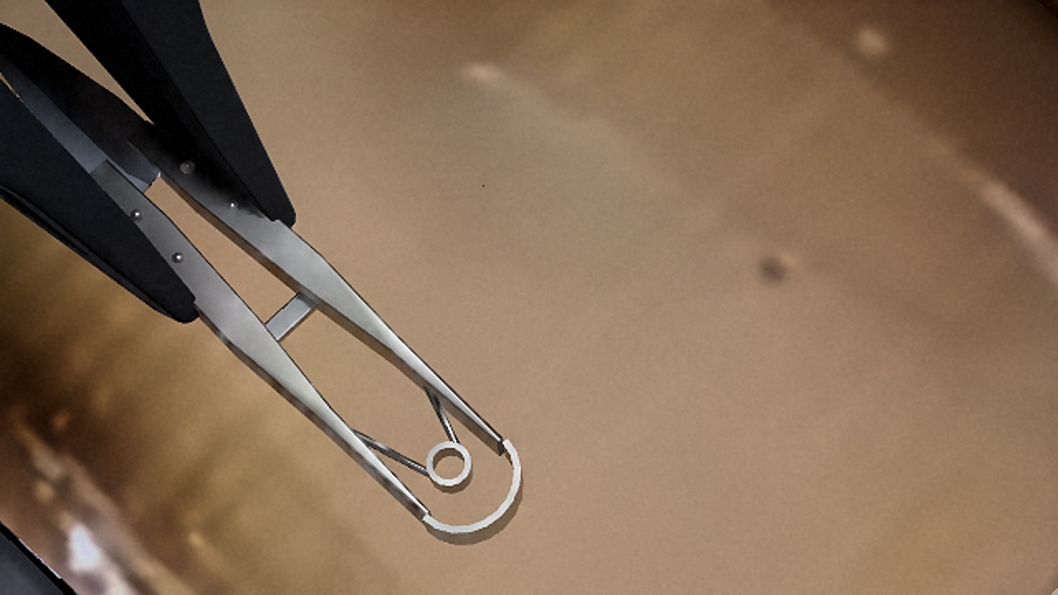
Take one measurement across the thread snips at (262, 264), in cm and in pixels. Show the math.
Physical span: about 1.7 cm
Edge pixels: (204, 323), (295, 232)
Span in the image = sqrt((295 - 204)^2 + (323 - 232)^2) = 129 px
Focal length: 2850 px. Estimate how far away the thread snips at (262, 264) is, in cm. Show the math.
Depth = focal length * physical span / span in the image = 2850 * 1.7 / 129 = 37.6 cm
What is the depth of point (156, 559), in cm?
45.3
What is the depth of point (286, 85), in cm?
47.5
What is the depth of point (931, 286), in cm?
46.5
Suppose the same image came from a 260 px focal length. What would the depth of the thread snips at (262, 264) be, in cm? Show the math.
Depth = focal length * physical span / span in the image = 260 * 1.7 / 129 = 3.4 cm
